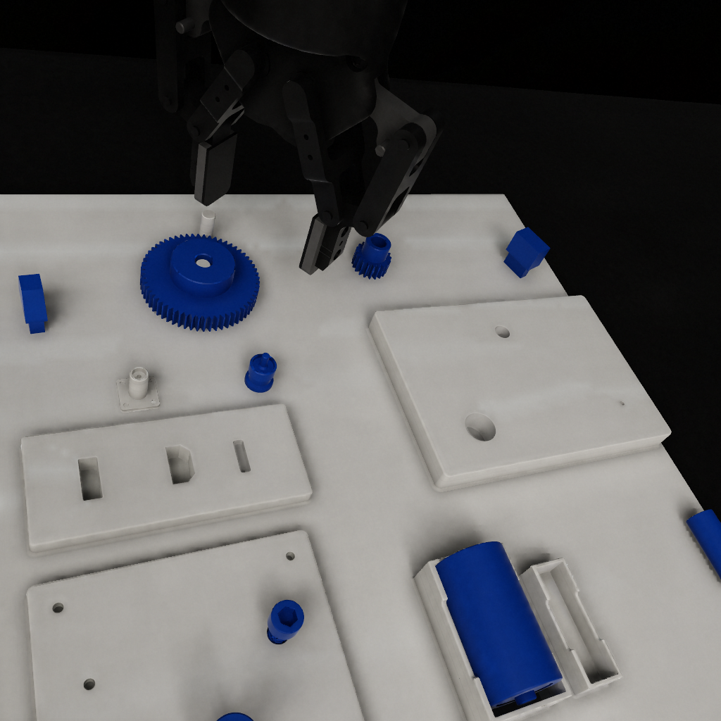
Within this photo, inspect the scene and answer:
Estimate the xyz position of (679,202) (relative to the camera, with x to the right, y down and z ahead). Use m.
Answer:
(0.271, -0.134, 0.598)

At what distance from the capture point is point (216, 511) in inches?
11.79

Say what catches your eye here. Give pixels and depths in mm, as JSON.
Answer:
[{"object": "large blue cylinder", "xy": [484, 588], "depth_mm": 285}, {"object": "small blue gear", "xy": [374, 258], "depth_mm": 416}, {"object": "small blue block", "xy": [31, 290], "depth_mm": 320}, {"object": "small blue bolt", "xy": [280, 619], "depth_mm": 265}]

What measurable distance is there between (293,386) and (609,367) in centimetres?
19.0

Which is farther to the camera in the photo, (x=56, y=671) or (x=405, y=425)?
(x=405, y=425)

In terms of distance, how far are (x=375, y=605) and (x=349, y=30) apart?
0.230 metres

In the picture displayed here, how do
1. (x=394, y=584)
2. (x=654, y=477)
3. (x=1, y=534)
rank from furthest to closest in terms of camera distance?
(x=654, y=477)
(x=394, y=584)
(x=1, y=534)

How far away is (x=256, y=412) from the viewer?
0.335m

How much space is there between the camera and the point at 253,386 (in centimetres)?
34.9

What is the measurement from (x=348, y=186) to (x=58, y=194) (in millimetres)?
176

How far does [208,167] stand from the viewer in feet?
1.157

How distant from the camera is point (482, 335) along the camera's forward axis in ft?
1.320

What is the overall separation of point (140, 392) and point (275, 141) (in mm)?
241

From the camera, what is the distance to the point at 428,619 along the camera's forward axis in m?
0.304

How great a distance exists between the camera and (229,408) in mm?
342

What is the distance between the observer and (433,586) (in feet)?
0.975

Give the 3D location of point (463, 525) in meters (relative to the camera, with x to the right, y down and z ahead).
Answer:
(0.050, 0.079, 0.338)

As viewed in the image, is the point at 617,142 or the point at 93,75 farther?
the point at 617,142
